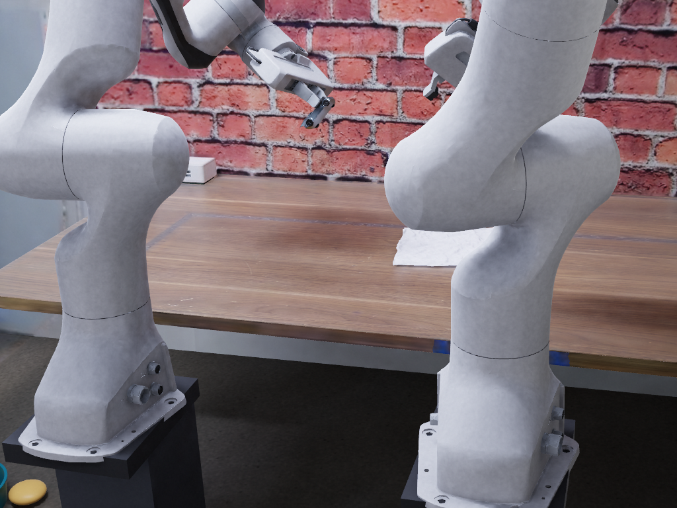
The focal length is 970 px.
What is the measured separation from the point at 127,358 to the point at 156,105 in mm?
1221

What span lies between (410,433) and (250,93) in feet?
3.77

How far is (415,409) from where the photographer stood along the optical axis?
2.95 meters

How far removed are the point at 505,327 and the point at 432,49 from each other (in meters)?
0.49

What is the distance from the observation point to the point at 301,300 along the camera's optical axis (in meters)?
1.61

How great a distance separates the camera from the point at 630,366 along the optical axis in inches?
54.29

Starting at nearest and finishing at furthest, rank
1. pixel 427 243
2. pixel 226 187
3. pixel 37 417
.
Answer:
pixel 37 417, pixel 427 243, pixel 226 187

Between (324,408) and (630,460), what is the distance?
2.968 ft

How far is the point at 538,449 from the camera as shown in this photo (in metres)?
1.04

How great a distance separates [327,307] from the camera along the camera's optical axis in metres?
1.58

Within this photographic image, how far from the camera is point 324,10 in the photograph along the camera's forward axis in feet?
6.89

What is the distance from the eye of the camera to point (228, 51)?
2200mm

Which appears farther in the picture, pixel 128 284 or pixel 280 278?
pixel 280 278

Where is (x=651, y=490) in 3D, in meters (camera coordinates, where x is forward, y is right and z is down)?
(2.518, 0.812, 0.613)

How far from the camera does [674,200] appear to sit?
2.00m

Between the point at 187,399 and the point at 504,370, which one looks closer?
the point at 504,370

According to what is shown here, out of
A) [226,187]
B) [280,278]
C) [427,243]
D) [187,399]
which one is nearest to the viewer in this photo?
[187,399]

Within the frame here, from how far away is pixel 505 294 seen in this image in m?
1.02

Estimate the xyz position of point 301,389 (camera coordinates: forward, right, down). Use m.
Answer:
(3.091, -0.119, 0.433)

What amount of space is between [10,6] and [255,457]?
1.65 meters

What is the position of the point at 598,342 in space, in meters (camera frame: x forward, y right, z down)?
(1.420, 0.381, 0.130)

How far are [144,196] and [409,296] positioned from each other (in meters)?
0.60
